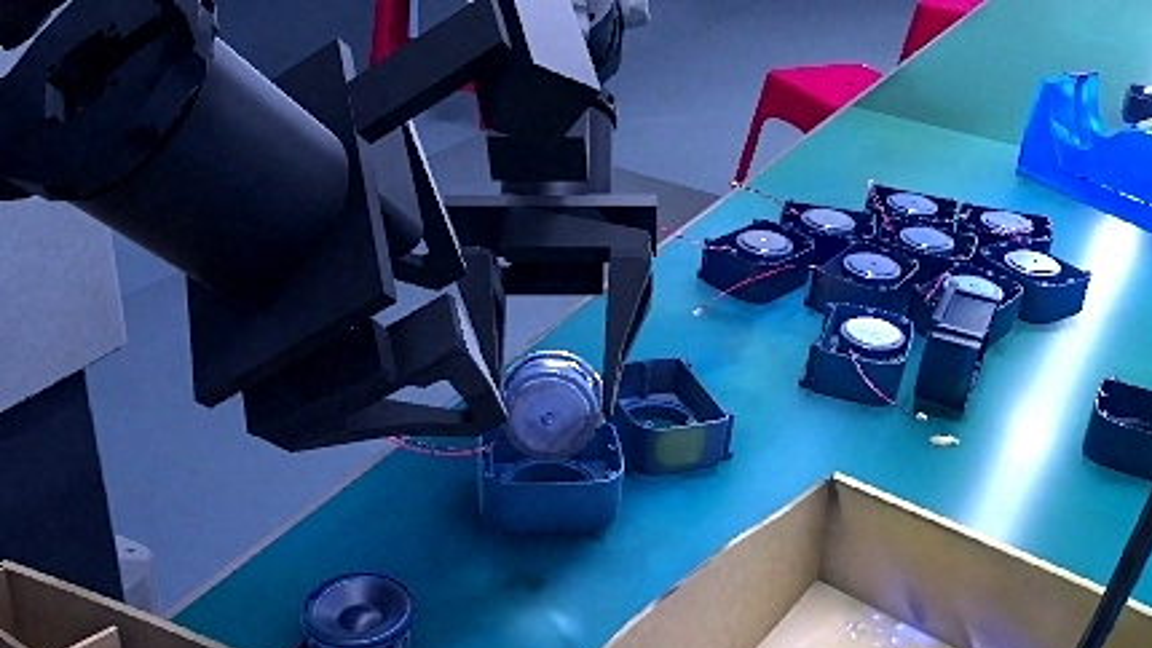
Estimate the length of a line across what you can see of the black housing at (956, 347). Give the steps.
Real span: about 3.7 cm
Opposite edges: (927, 339), (982, 354)
Apparent span = sqrt((982 - 927)^2 + (354 - 339)^2) = 57 px
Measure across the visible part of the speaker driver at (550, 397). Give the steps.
Real span: about 5.3 cm
Opposite edges: (547, 351), (556, 460)
Apparent span = sqrt((556 - 547)^2 + (460 - 351)^2) = 109 px
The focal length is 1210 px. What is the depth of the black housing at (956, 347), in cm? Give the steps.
Depth = focal length * real span / apparent span = 1210 * 3.7 / 57 = 78.5 cm
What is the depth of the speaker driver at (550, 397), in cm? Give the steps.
Depth = focal length * real span / apparent span = 1210 * 5.3 / 109 = 58.8 cm
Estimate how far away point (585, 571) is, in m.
0.64
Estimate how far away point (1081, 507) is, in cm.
74.4
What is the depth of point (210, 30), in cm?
28.6
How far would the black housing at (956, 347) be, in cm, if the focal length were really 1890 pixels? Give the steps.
Depth = focal length * real span / apparent span = 1890 * 3.7 / 57 = 122.7 cm
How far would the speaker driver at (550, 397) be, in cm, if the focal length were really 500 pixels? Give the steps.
Depth = focal length * real span / apparent span = 500 * 5.3 / 109 = 24.3 cm
